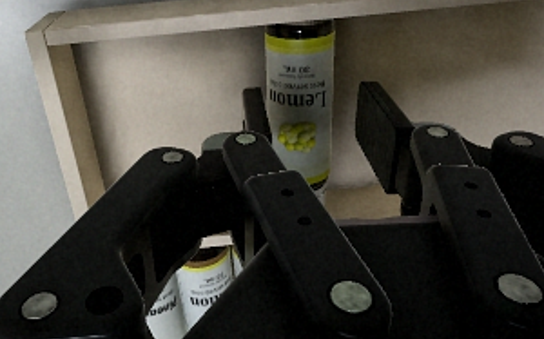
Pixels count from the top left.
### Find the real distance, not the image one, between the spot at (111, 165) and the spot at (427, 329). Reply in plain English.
The vector from the spot at (111, 165) to the spot at (427, 329) has a length of 15.0 centimetres.

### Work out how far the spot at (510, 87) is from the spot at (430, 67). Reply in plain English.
The vector from the spot at (510, 87) to the spot at (430, 67) has a length of 3.5 centimetres.

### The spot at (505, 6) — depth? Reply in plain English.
The range from the camera to the spot at (505, 6) is 18.2 centimetres.

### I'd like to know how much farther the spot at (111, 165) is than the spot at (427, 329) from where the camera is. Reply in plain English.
The additional distance from the camera to the spot at (111, 165), beyond the spot at (427, 329), is 11.8 centimetres.

